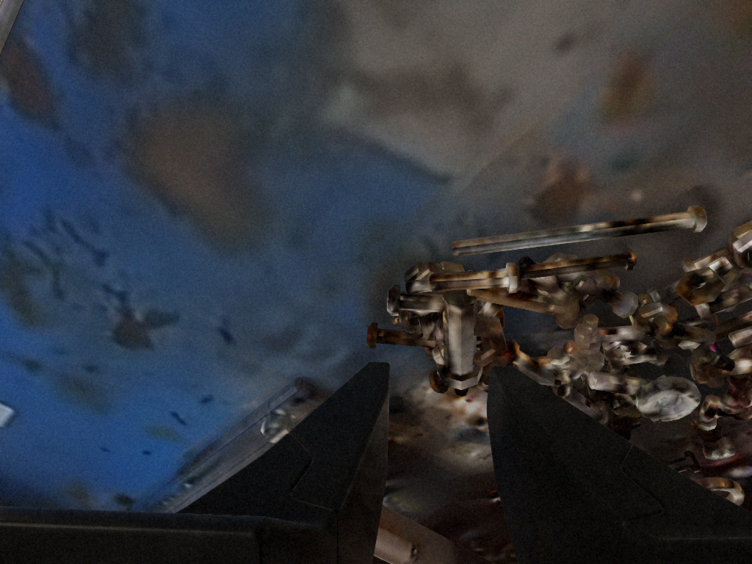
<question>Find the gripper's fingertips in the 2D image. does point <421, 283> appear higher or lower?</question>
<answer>In the 2D image, point <421, 283> appears higher than the gripper's fingertips.</answer>
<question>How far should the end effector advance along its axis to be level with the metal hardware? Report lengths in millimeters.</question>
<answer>11 millimeters ahead.</answer>
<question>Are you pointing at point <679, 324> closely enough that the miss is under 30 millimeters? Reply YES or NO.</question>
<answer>NO.</answer>
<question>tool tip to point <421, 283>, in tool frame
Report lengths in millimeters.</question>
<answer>3 millimeters left, 19 millimeters up and 7 millimeters forward from the fingertips.</answer>
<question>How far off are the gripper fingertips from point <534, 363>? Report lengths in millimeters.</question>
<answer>Looks like 28 millimeters.</answer>
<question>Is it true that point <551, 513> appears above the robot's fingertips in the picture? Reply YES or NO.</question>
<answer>NO.</answer>
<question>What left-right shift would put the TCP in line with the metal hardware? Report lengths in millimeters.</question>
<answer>Approximately 5 millimeters right.</answer>
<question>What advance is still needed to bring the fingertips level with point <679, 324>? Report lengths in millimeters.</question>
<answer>Estimated 9 millimeters.</answer>
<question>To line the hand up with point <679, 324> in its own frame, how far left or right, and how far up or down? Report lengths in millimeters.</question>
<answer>To line the gripper up with point <679, 324> in its own frame, it should move 48 millimeters right and 10 millimeters up.</answer>
